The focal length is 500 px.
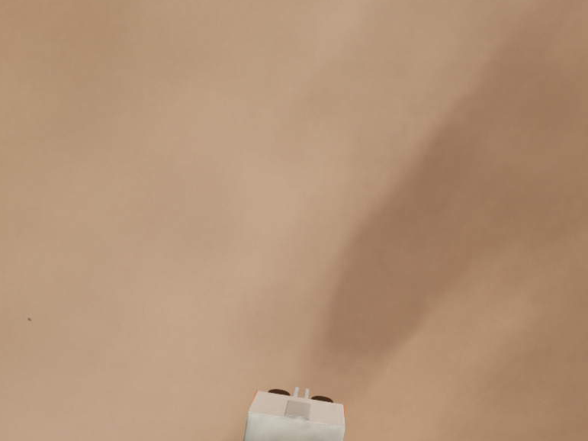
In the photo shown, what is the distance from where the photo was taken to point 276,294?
0.799ft

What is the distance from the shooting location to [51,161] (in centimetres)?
24.5

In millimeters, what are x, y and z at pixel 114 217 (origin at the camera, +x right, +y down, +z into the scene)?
(-86, -1, 245)

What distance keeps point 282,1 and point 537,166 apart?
146 millimetres

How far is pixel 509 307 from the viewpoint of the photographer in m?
0.240

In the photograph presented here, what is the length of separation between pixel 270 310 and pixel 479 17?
0.173 m

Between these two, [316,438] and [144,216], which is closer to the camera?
[316,438]

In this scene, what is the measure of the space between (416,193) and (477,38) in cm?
7.9

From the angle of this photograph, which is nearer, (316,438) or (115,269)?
(316,438)

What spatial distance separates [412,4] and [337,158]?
8.0cm

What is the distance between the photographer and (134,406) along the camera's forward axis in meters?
0.247

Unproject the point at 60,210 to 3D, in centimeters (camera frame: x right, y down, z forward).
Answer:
(-11.1, -0.4, 24.6)

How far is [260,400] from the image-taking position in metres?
0.164

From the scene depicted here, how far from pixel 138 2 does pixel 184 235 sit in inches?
4.32

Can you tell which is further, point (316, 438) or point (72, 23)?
point (72, 23)

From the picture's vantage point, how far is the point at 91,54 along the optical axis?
243 millimetres

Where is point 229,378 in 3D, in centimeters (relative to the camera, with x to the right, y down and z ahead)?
(-3.2, 7.8, 24.5)

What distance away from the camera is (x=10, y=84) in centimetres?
24.4

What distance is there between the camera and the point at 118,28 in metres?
0.242

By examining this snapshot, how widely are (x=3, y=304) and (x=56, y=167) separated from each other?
0.071 m

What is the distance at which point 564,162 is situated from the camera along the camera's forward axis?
0.779ft
